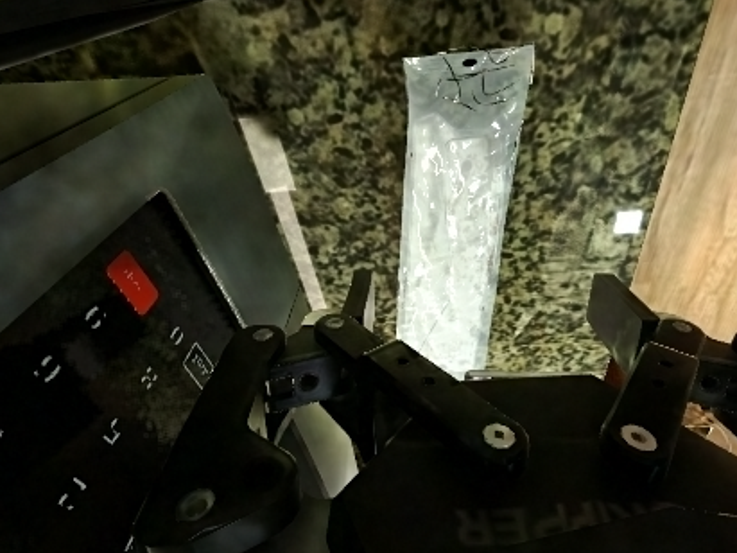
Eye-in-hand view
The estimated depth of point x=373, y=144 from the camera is 0.19 m.
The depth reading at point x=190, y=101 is 0.15 m.
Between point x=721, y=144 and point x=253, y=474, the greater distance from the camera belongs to point x=721, y=144.
